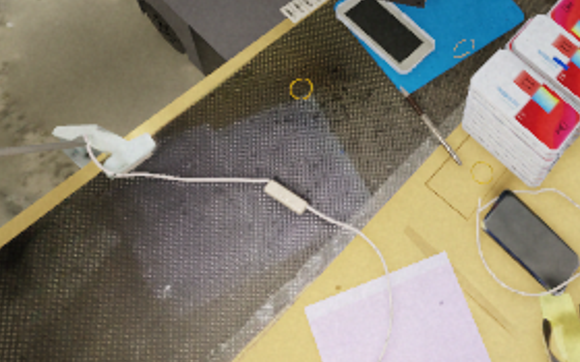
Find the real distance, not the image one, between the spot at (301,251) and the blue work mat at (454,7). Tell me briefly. They're about 51.6 centimeters apart.
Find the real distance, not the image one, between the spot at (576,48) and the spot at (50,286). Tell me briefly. They're about 79.5 centimeters apart.
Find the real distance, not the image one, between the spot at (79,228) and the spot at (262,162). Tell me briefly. They're about 24.2 centimeters apart.
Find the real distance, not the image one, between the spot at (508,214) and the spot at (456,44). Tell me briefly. They're about 31.7 centimeters apart.
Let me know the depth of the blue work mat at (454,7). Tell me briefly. Approximately 83.4 centimeters.
